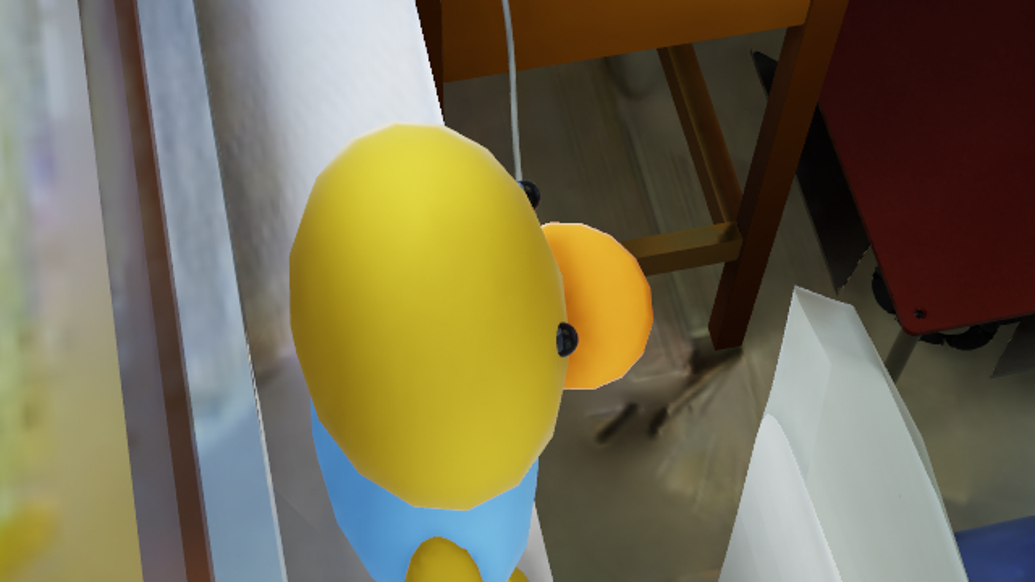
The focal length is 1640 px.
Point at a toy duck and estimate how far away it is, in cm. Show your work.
Pixel: (466, 341)
Opposite edges: (289, 292), (554, 426)
Size in the image = sqrt((554 - 289)^2 + (426 - 292)^2) = 297 px
True size: about 8.6 cm
Depth = focal length * true size / size in the image = 1640 * 8.6 / 297 = 47.5 cm
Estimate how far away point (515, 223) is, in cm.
46.5
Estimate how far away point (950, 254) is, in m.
1.550
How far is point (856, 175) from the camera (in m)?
1.592
